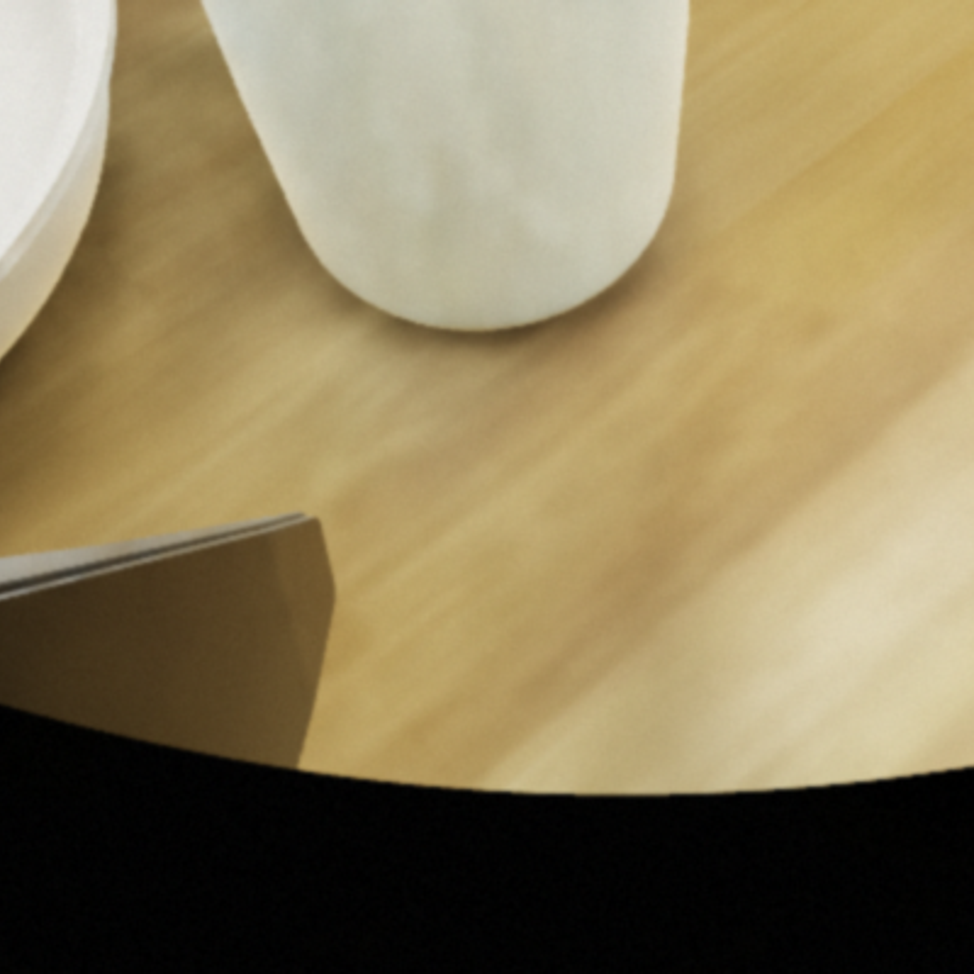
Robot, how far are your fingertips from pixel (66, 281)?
That's about 6.4 inches.
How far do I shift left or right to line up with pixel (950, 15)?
It comes to 2.3 inches right.
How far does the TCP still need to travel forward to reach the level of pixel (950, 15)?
Close to 6.6 inches.
